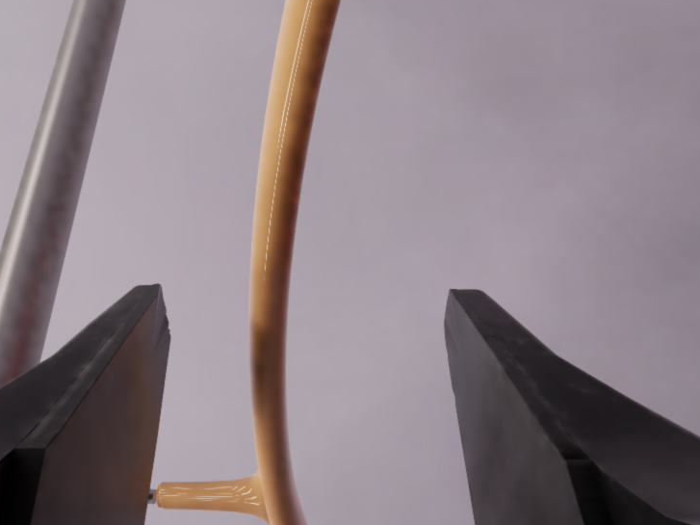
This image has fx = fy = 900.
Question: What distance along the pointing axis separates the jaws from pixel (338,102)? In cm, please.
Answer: 30.4 centimeters.

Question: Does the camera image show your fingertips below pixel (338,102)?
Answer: Yes.

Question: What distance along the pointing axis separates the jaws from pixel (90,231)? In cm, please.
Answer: 25.6 centimeters.

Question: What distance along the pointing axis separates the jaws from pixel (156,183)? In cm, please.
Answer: 27.6 centimeters.

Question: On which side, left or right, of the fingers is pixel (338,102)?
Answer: Right.

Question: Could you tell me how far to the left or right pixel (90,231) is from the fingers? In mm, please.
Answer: 140 millimeters left.

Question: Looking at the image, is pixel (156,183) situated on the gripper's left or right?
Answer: Left.

